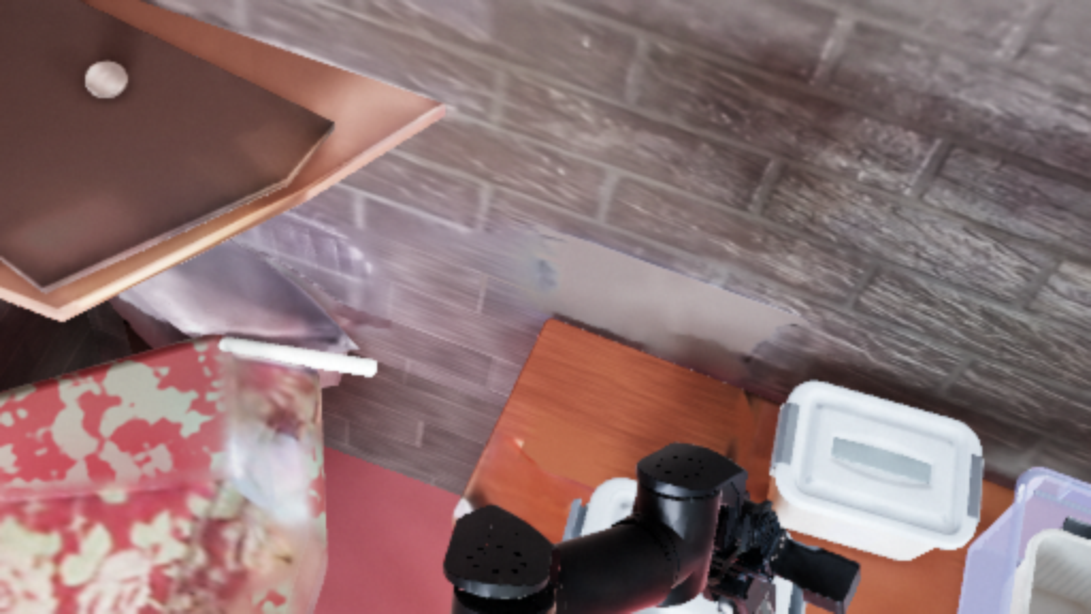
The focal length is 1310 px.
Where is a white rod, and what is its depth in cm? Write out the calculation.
Position in the image: (229, 342)
Edges: (219, 344), (377, 368)
Apparent size = sqrt((377 - 219)**2 + (368 - 344)**2) = 160 px
Actual size ~ 22.5 cm
Depth = focal length * actual size / apparent size = 1310 * 22.5 / 160 = 184.2 cm
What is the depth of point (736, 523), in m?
1.208
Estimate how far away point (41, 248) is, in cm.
131.5
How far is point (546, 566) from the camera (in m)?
0.980
